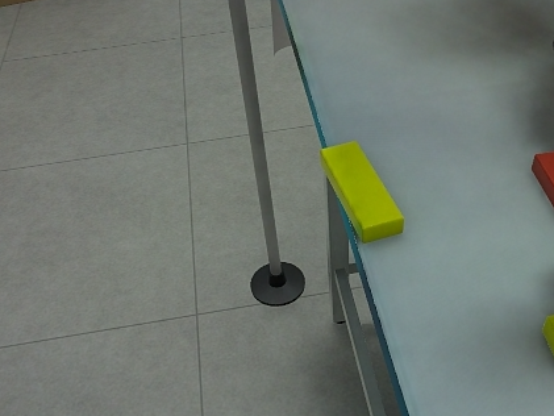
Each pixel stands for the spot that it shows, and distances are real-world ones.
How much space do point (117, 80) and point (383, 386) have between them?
4.399 ft

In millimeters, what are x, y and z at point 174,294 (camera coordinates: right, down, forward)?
(-223, 189, 1368)

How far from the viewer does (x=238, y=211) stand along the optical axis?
154.1 cm

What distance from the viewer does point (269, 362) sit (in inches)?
47.91

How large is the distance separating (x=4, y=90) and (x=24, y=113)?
0.17 m

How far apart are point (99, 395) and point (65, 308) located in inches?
9.77

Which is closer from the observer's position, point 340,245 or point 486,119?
point 486,119

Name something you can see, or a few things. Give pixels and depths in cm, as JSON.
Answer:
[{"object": "long yellow block", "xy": [367, 199], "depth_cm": 42.9}]

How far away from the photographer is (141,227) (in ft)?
5.03

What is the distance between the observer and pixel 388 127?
512 mm

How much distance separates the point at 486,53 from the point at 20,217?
1.32 metres

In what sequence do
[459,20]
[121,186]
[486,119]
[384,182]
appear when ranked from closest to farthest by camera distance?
[384,182] → [486,119] → [459,20] → [121,186]

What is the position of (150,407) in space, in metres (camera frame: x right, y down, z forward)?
(-0.238, 0.376, 1.171)

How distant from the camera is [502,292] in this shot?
380 mm

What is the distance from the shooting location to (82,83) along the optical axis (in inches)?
80.10

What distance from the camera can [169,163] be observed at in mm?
1701

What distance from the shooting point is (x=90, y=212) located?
5.208 ft

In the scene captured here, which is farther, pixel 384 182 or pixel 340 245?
pixel 340 245
